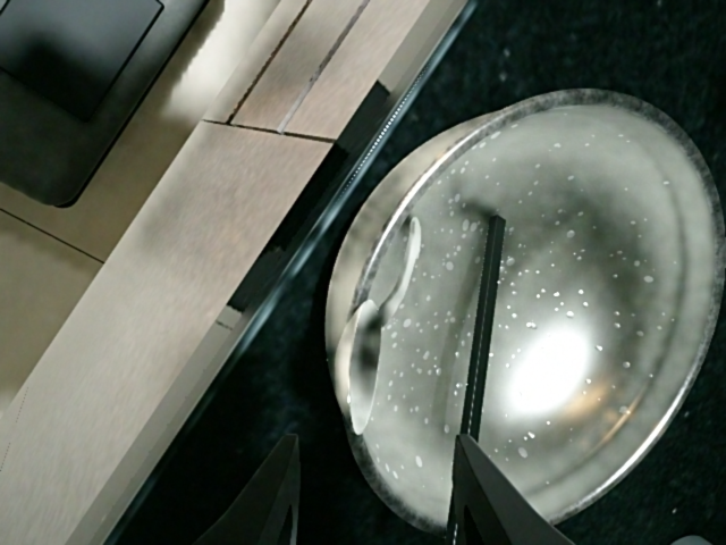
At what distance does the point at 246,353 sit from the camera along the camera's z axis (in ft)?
0.781

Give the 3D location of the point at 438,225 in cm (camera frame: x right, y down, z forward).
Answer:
(3.4, -2.1, 24.3)

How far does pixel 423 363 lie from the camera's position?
0.260m

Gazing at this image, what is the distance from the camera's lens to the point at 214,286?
38.4 cm

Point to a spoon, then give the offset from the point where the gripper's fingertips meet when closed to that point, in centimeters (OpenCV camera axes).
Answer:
[353, 391], offset (-0.6, -0.7, 3.3)

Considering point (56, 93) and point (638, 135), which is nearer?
point (638, 135)

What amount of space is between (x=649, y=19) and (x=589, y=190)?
4.02 inches

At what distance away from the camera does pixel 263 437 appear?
25.3 cm

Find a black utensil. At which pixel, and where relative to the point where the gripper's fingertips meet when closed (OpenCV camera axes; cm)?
(470,403), offset (4.1, 1.2, 9.7)

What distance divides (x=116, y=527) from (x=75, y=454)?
0.240m

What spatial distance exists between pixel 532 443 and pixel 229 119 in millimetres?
588

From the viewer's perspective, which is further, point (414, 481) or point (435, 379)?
point (435, 379)

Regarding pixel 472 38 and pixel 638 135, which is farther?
pixel 472 38

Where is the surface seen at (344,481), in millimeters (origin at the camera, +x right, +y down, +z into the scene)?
(-10, 107, 278)

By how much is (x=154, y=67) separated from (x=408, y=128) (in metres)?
0.686

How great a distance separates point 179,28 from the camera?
79.4 centimetres

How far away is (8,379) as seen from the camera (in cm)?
100.1

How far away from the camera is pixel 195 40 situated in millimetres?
973

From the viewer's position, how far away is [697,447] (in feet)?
1.310
